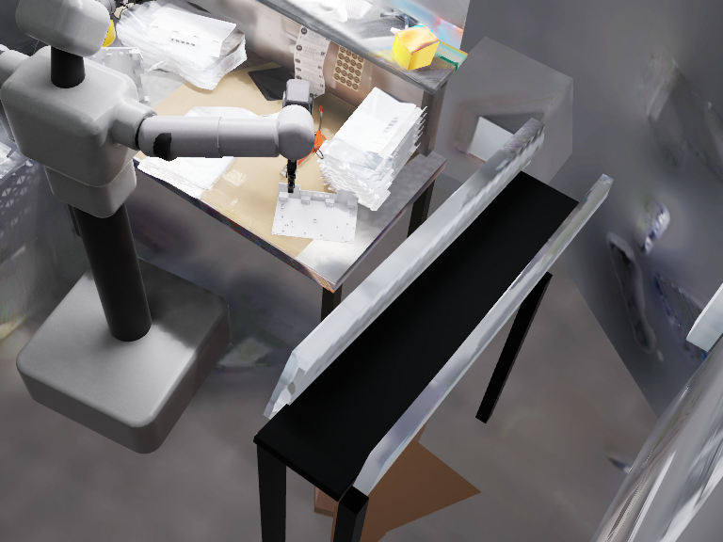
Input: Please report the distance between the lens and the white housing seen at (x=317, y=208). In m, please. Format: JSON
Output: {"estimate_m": 2.44}
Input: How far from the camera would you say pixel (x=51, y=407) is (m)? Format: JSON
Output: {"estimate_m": 2.78}
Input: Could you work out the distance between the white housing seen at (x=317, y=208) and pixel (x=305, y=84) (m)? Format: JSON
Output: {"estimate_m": 0.38}
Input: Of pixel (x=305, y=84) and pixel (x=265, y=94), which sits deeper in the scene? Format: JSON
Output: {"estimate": "pixel (x=265, y=94)"}
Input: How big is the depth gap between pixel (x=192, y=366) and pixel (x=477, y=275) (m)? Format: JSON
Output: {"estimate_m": 0.69}
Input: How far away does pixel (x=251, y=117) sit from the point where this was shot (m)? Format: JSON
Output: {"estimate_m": 2.61}
